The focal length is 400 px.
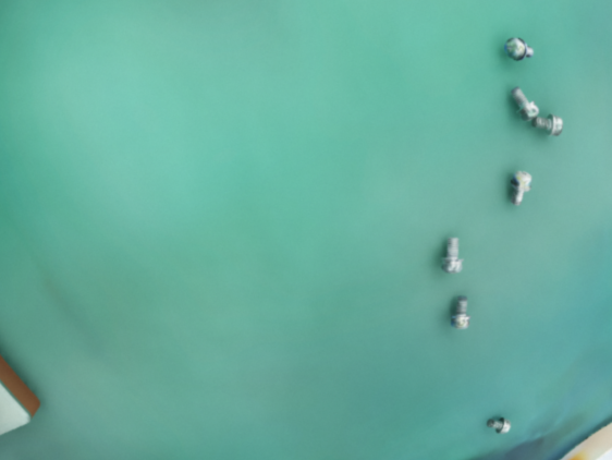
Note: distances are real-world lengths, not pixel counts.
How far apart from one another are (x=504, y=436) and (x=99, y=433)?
14.1 cm

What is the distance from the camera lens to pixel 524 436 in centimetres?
12.6

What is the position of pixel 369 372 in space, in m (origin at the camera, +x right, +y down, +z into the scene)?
(0.018, 0.039, 0.105)

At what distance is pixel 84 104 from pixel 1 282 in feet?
0.182

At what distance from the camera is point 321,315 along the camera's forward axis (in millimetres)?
98

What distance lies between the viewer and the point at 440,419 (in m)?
0.115

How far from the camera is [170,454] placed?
0.355 feet

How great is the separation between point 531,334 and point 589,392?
2.27 inches

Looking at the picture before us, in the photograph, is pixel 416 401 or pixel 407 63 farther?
pixel 416 401

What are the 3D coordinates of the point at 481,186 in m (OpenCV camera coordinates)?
(0.044, -0.010, 0.093)

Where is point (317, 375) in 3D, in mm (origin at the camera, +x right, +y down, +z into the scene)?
(4, 39, 104)

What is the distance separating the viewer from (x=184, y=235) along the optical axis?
8.8 cm

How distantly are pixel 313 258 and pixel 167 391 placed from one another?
0.183ft

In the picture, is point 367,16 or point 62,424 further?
point 62,424

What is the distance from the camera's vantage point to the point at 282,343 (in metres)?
0.099

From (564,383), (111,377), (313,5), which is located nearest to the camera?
(313,5)

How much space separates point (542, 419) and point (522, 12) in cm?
13.8

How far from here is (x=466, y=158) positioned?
9.1cm

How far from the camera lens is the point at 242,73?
8.0cm

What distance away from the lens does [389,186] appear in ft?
0.297

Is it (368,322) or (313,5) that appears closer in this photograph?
(313,5)

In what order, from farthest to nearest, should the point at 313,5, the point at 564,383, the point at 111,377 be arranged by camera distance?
1. the point at 564,383
2. the point at 111,377
3. the point at 313,5

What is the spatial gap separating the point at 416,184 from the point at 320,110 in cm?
2.8
